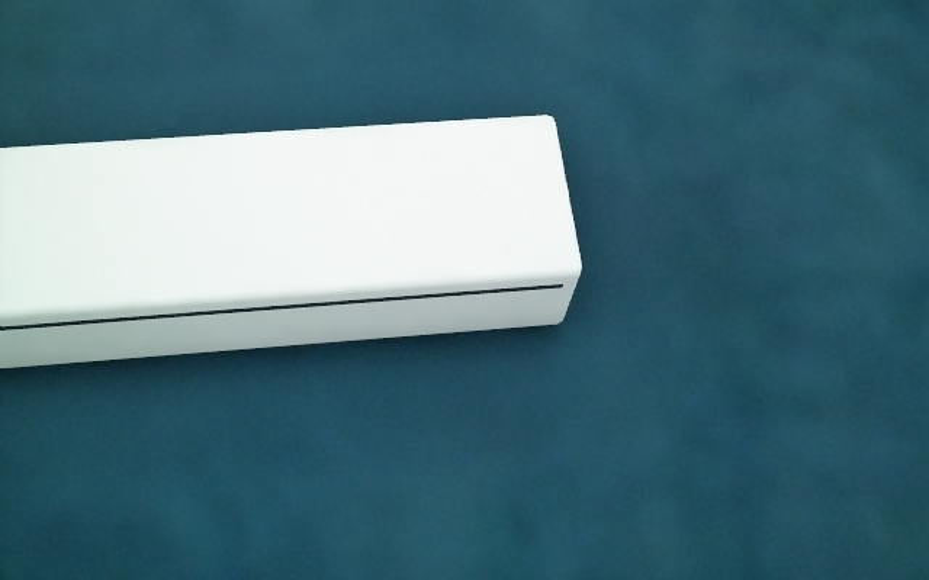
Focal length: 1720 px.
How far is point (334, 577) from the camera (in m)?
0.28
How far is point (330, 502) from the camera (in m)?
0.28
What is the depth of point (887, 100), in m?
0.33
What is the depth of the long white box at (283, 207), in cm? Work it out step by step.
Actual size ≈ 3.6 cm
Endpoints: (279, 132), (292, 344)
Apparent size = √((292 - 279)² + (344 - 132)²) = 212 px
Depth = focal length × actual size / apparent size = 1720 × 3.6 / 212 = 29.2 cm
